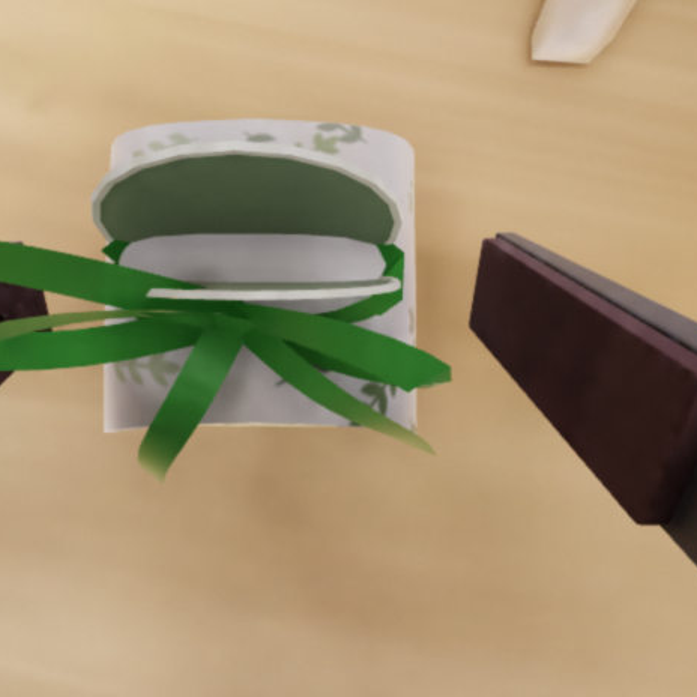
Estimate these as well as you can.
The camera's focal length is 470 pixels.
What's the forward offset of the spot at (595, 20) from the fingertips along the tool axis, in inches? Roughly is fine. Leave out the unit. 3
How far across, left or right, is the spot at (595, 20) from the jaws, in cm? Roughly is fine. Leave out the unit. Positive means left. -10
